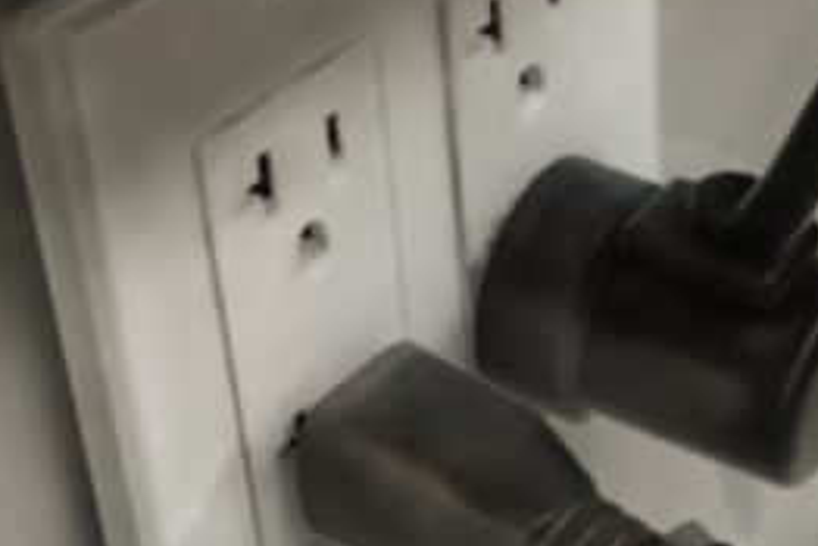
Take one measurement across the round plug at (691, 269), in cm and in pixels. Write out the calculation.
Real span ~ 3.9 cm
Endpoints: (642, 433), (722, 171)
Span in pixels = sqrt((722 - 642)**2 + (433 - 171)**2) = 274 px
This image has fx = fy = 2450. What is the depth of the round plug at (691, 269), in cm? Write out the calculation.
Distance from the camera = focal length * real span / span in pixels = 2450 * 3.9 / 274 = 34.9 cm
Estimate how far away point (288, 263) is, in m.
0.306
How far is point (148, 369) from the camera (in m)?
0.292
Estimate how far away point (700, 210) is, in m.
0.327
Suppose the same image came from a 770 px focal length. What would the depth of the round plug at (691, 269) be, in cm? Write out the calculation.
Distance from the camera = focal length * real span / span in pixels = 770 * 3.9 / 274 = 11.0 cm
